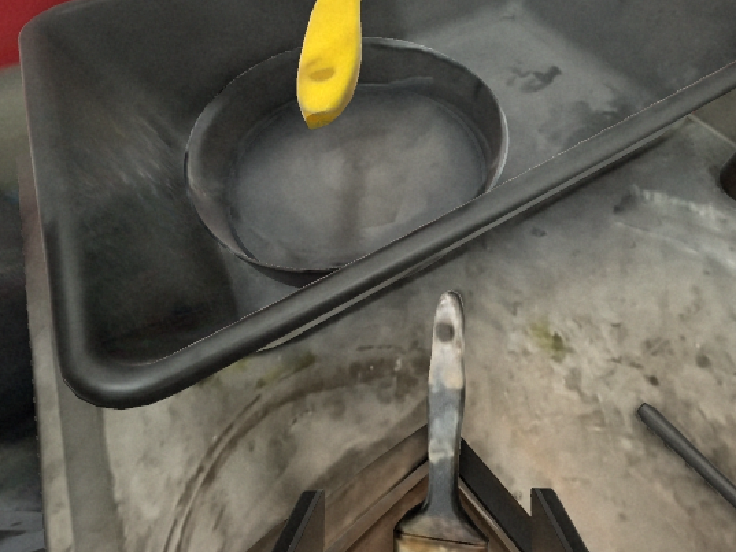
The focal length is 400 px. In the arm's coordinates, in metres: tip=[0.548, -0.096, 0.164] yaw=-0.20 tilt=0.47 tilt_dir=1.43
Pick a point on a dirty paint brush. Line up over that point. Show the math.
Dirty paint brush: pixel (451, 538)
Going straight down, the gripper lands at: (431, 503)
Offset right in the image ≈ 0.010 m
Offset up in the image ≈ -0.015 m
Image right, in the arm's axes = (cos(yaw), sin(yaw)) = (cos(-0.20), sin(-0.20)) = (0.980, -0.199)
Image up, in the arm's axes = (-sin(yaw), cos(yaw)) = (0.199, 0.980)
Move = offset right × image right + offset up × image up = 0.010 × (0.980, -0.199) + (-0.015) × (0.199, 0.980) = (0.007, -0.017) m
Goal = tip + move = (0.548, -0.096) + (0.007, -0.017) = (0.555, -0.113) m
Distance to move = √(0.007² + (-0.017)²) = 0.018 m
Lined up already (within 0.02 m)? 0.018 < 0.02, so yes
